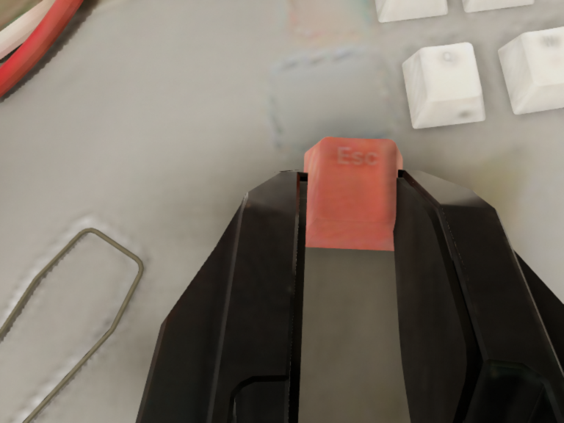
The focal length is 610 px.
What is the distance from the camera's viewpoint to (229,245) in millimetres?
80

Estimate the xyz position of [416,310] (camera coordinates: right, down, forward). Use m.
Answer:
(0.018, 0.013, 0.082)

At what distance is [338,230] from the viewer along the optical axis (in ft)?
0.342

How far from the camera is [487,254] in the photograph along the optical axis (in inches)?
2.70

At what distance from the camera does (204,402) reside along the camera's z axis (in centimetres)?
6.1

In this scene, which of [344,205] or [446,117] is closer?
[344,205]

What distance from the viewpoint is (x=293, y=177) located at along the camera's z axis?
0.327ft

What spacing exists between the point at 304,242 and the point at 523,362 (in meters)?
0.028

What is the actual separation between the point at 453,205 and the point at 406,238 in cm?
1.6

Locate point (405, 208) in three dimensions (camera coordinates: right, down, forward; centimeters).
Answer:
(1.9, -0.1, 9.3)

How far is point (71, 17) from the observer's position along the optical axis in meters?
0.157

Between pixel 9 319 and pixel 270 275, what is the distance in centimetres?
10.0

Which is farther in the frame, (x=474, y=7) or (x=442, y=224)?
(x=474, y=7)

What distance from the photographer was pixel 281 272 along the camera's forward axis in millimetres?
68

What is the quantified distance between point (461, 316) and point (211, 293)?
0.096 feet

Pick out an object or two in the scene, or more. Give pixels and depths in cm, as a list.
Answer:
- red cable [31, 46]: 15.4 cm

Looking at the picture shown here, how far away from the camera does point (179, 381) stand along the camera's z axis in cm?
6.4

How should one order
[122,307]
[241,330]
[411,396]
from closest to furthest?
[241,330], [411,396], [122,307]
